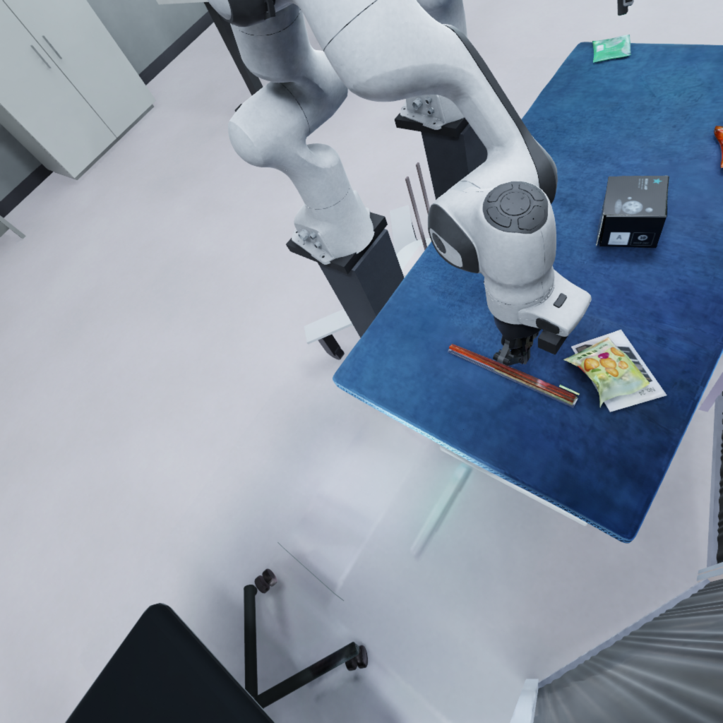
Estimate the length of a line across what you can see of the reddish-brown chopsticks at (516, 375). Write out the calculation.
Actual span ~ 24.6 cm
Opposite edges: (449, 346), (576, 402)
Span in the image = sqrt((576 - 449)**2 + (402 - 346)**2) = 139 px
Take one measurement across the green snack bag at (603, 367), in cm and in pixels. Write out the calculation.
Actual span ~ 10.4 cm
Opposite edges: (588, 347), (624, 394)
Span in the image = sqrt((624 - 588)**2 + (394 - 347)**2) = 59 px
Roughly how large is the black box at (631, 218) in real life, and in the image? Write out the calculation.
Actual span ~ 13.2 cm
Opposite edges: (630, 246), (634, 175)
Span in the image = sqrt((634 - 630)**2 + (246 - 175)**2) = 71 px
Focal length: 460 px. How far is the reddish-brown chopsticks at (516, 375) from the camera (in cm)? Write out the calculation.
Distance = focal length * actual span / span in the image = 460 * 24.6 / 139 = 81.4 cm
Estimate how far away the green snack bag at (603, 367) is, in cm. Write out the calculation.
Distance = focal length * actual span / span in the image = 460 * 10.4 / 59 = 81.1 cm
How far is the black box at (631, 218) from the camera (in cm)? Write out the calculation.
Distance = focal length * actual span / span in the image = 460 * 13.2 / 71 = 85.5 cm
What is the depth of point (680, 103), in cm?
104.4
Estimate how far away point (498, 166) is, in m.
0.581
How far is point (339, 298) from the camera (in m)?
1.310
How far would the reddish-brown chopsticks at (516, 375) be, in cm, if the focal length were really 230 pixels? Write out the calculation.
Distance = focal length * actual span / span in the image = 230 * 24.6 / 139 = 40.7 cm
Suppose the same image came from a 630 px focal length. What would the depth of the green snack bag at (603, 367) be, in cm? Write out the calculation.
Distance = focal length * actual span / span in the image = 630 * 10.4 / 59 = 111.1 cm
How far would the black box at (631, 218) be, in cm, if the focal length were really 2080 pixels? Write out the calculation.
Distance = focal length * actual span / span in the image = 2080 * 13.2 / 71 = 386.7 cm
